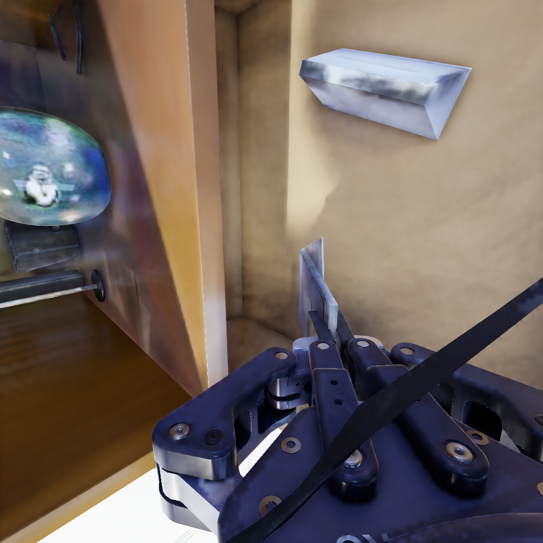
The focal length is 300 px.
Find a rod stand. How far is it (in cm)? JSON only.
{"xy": [98, 283], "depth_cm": 38.3}
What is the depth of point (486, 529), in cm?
3.6
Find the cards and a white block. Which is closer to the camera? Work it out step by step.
Cards: pixel (313, 263), depth ≈ 19.9 cm
White block: pixel (422, 113), depth ≈ 16.8 cm
Depths: 16.8 < 19.9
Closer: white block
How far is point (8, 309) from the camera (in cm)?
41.9
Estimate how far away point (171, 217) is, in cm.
21.7
